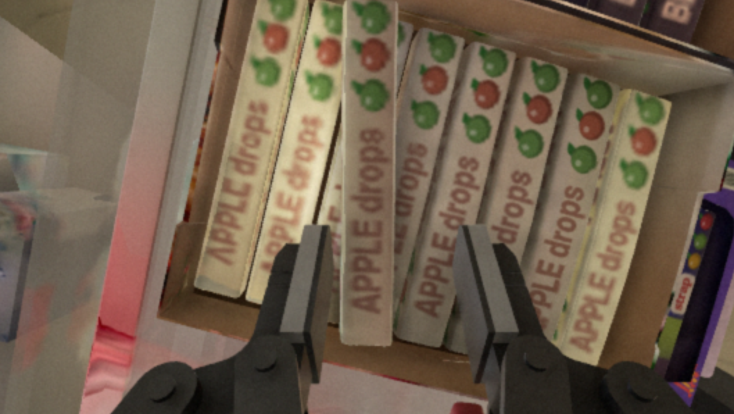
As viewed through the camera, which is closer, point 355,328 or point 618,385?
point 618,385

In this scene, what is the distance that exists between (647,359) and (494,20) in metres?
0.118

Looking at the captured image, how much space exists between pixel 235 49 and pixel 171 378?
0.101 metres

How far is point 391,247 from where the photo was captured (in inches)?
5.20

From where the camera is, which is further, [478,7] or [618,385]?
[478,7]

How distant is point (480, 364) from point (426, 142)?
7.4cm

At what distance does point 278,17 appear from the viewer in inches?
5.52

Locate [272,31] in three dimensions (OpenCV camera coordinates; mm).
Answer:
(-31, -57, 141)

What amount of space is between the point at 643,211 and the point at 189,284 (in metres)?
0.162

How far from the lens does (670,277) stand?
5.22 inches

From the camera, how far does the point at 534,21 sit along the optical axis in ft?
0.415

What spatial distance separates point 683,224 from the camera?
13.1cm

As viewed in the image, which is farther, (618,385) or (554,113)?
(554,113)

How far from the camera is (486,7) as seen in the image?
0.127 m

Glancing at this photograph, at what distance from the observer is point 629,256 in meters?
0.146

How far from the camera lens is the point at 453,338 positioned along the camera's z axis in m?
0.150

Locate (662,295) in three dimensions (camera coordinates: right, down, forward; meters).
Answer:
(0.095, 0.028, 0.134)

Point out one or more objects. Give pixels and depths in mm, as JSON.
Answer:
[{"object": "white candy box", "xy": [372, 111], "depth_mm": 128}]
